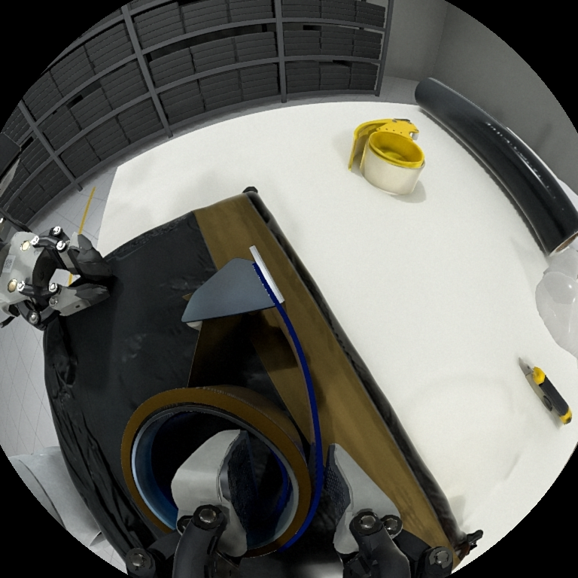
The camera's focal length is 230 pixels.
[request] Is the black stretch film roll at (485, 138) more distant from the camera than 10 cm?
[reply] yes
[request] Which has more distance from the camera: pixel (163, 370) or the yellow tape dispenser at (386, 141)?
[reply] yellow tape dispenser at (386, 141)
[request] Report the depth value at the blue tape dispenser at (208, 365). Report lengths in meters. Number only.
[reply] 0.103
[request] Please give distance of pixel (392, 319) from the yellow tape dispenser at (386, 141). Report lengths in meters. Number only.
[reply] 0.246
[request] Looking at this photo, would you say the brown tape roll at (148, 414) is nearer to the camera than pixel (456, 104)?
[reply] yes
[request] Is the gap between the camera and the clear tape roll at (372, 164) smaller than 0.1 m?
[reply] no
